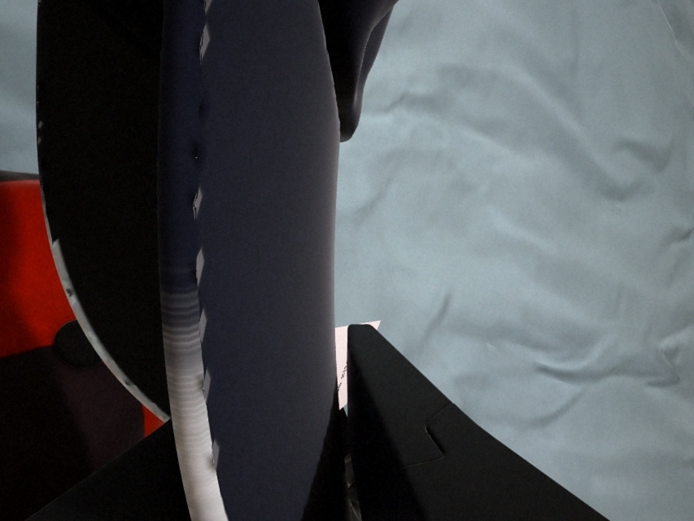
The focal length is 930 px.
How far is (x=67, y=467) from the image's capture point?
232 mm

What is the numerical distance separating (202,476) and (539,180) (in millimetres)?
629

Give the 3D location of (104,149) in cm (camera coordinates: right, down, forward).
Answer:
(-5.5, -2.5, 20.9)

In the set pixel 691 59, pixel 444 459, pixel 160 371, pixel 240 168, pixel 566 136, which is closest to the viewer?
pixel 240 168

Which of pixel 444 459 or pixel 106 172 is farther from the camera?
pixel 106 172

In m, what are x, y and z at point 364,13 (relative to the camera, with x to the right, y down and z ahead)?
(0.002, -0.028, 0.104)

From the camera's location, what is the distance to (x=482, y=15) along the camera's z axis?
64.9cm

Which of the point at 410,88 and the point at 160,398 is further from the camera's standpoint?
the point at 410,88

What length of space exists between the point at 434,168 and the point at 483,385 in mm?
145

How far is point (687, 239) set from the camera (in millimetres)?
831

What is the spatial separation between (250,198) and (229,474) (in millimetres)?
26

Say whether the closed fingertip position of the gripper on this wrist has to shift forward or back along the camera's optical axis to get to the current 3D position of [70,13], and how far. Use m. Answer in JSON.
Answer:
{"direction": "forward", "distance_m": 0.056}

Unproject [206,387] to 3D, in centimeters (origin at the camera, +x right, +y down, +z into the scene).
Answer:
(-1.2, 1.1, 8.0)

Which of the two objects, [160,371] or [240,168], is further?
[160,371]

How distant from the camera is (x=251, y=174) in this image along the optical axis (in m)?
0.086

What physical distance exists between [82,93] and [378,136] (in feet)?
1.169

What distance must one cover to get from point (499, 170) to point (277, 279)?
0.572 m

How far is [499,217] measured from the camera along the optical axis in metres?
0.644

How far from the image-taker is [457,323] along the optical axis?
0.599m

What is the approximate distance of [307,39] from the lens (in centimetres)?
9.6

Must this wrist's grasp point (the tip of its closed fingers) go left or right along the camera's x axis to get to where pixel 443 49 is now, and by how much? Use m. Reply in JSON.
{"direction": "right", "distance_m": 0.067}

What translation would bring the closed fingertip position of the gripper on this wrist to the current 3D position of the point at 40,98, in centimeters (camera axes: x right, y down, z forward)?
(-6.8, -5.1, 5.7)

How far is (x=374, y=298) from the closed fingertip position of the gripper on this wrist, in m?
0.390

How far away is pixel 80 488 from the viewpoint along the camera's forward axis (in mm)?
97

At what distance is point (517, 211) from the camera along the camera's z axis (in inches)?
25.91

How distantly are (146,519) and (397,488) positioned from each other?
0.029 metres

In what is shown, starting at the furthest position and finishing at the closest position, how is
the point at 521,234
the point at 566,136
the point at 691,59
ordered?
the point at 691,59
the point at 566,136
the point at 521,234
